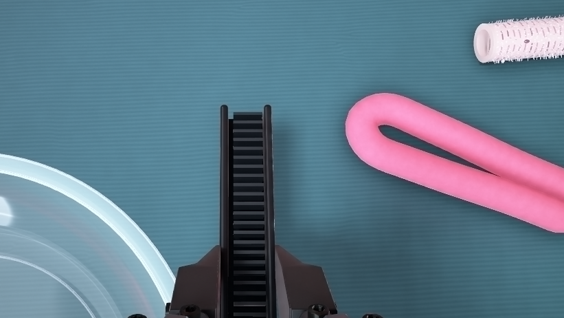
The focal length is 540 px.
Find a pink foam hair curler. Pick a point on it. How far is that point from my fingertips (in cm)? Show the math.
Where the fingertips would meet: at (246, 247), depth ≈ 20.2 cm
Pink foam hair curler: at (521, 179), depth ≈ 27.2 cm
Forward = object depth - fingertip depth = 27.2 - 20.2 = 7.0 cm
Right of the fingertips ≈ 14.1 cm
Down from the fingertips ≈ -2.1 cm
Total distance = √(forward² + right² + down²) = √(7.0² + 14.1² + (-2.1)²) = 15.9 cm
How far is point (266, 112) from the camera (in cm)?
21.1
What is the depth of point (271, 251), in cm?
19.5
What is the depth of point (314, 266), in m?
0.17
